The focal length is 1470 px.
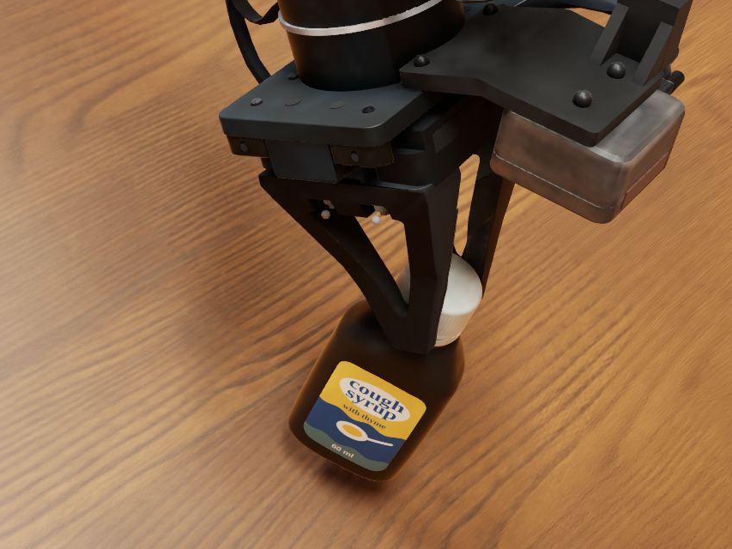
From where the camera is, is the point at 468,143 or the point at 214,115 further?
the point at 214,115

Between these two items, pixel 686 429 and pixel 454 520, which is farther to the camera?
pixel 686 429

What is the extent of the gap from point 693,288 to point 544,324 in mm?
95

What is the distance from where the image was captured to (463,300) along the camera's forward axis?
1.689 feet

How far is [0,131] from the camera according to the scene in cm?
67.7

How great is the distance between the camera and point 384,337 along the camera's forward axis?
1.735ft

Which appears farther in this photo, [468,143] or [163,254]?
[163,254]

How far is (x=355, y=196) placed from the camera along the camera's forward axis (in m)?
0.468

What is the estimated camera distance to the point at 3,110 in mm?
686

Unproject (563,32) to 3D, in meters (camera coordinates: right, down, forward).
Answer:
(0.060, -0.074, 0.449)

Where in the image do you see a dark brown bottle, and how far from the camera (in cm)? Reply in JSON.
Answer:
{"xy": [376, 384], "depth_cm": 54.3}

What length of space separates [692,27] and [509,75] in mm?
502

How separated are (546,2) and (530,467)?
24.7 centimetres

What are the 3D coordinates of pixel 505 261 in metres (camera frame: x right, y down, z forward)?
(0.069, -0.007, 0.723)

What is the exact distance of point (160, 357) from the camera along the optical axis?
2.048ft

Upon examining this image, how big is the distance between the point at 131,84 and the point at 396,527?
26.3 centimetres

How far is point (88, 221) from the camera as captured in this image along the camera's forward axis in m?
0.659

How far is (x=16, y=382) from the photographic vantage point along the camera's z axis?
23.42 inches
